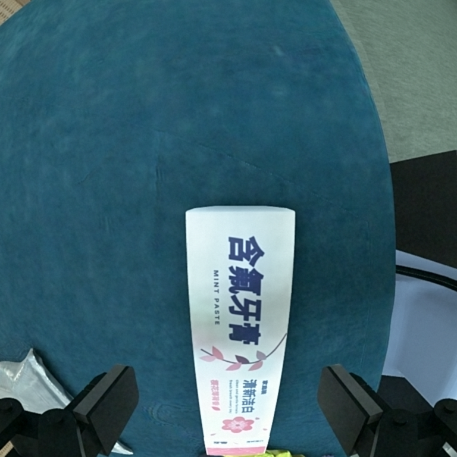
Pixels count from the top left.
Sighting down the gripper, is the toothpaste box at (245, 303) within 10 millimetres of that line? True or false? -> false
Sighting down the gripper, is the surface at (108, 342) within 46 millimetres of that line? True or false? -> false
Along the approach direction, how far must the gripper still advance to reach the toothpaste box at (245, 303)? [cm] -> 3.3
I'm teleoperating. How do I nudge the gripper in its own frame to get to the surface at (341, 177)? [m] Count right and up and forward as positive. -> [+0.083, +0.108, +0.063]
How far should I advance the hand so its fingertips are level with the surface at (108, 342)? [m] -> 0.083
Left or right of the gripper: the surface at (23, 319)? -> left
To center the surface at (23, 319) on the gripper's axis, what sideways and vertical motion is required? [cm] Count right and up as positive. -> [-23.0, -3.1]
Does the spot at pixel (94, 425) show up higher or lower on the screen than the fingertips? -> lower
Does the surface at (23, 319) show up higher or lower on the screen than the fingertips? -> higher
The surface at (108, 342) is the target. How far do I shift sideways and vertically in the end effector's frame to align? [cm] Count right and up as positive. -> [-10.7, -3.1]
